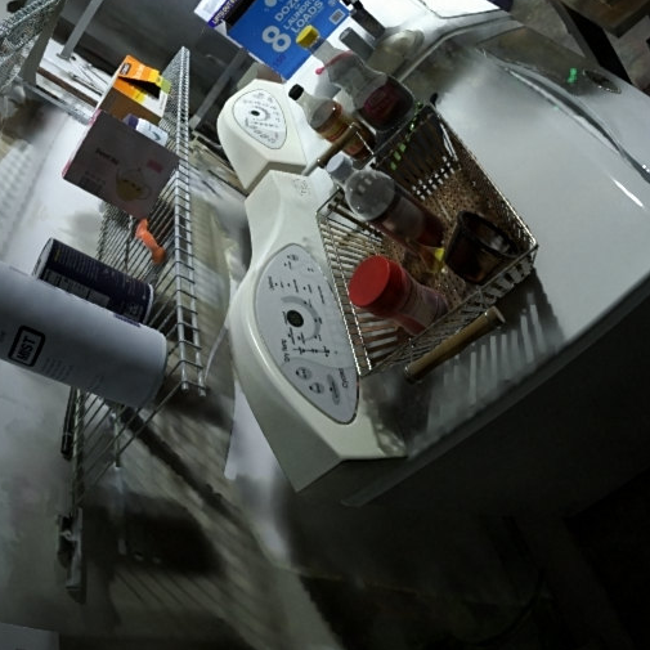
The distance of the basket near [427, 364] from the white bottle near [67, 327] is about 33 centimetres.
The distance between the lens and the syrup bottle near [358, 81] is 80 centimetres.
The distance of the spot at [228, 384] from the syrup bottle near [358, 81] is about 63 centimetres.
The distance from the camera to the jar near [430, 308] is 61 centimetres.
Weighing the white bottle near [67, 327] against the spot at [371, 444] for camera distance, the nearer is the white bottle near [67, 327].
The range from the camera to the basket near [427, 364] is 47 centimetres.
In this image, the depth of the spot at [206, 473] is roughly 81 centimetres.
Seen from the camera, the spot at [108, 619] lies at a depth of 52 centimetres.
